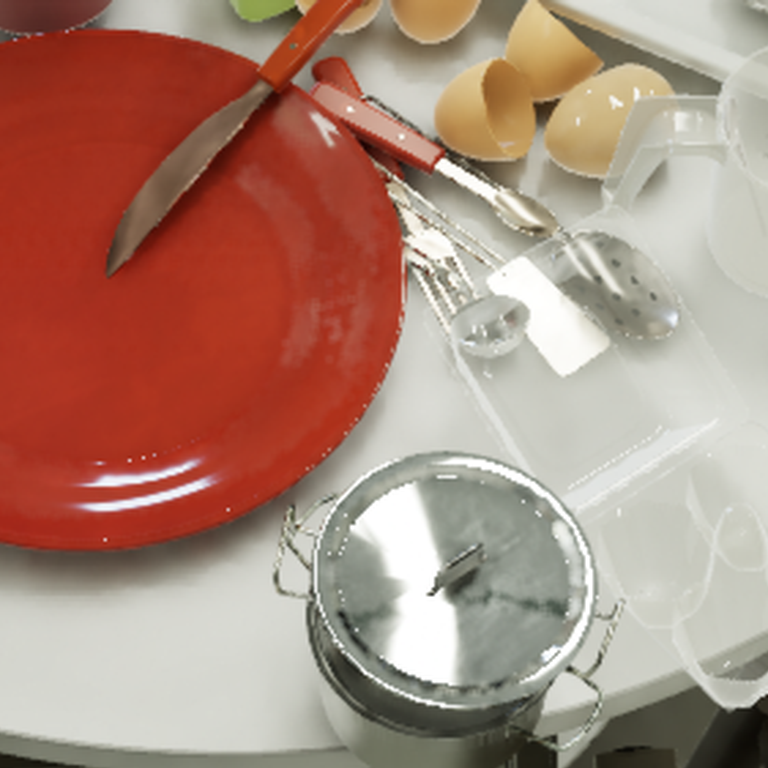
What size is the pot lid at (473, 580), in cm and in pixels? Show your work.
Physical size ≈ 10.1 cm
Opposite edges: (312, 580), (597, 580)
Size in pixels = 597 − 312 = 285 px
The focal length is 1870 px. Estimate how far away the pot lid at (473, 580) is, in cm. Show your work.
Depth = focal length × physical size / size in pixels = 1870 × 10.1 / 285 = 66.3 cm
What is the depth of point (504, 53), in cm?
87.7
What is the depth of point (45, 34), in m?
0.831
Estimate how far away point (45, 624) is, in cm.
73.8
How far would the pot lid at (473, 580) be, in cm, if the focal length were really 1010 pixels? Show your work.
Depth = focal length × physical size / size in pixels = 1010 × 10.1 / 285 = 35.8 cm
